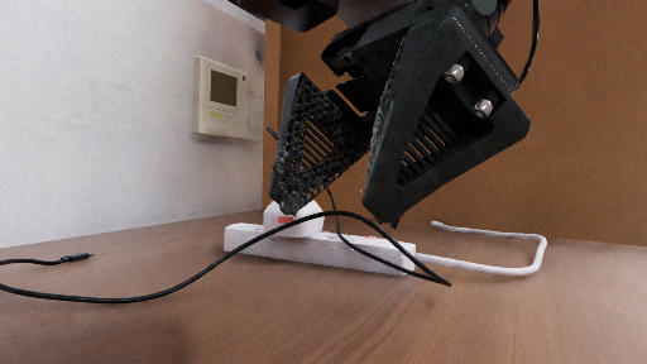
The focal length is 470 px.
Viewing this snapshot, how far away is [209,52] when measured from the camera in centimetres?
79.0

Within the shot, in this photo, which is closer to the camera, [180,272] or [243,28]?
[180,272]

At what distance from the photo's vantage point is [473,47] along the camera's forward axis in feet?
0.61

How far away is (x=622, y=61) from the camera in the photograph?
2.387ft

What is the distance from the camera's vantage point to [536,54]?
77.9cm

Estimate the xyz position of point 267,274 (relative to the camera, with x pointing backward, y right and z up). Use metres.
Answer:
(-0.427, -0.051, -0.084)

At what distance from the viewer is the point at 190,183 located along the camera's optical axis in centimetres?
76.1

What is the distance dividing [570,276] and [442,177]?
0.37 meters

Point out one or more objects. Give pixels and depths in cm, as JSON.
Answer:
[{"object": "white power cord", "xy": [527, 269], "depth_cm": 46.8}, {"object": "black charging cable", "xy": [224, 257], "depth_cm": 35.6}]

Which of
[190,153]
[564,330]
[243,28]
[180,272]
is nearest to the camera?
[564,330]

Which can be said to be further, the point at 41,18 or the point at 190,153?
the point at 190,153

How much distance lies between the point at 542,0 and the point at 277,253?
62.0 cm

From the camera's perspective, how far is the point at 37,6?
0.50m

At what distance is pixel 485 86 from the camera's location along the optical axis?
197mm

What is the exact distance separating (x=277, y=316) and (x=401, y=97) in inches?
7.44

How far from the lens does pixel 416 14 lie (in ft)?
0.67

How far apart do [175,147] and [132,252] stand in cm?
26.2

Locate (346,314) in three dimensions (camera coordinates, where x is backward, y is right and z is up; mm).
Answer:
(-328, 16, -92)
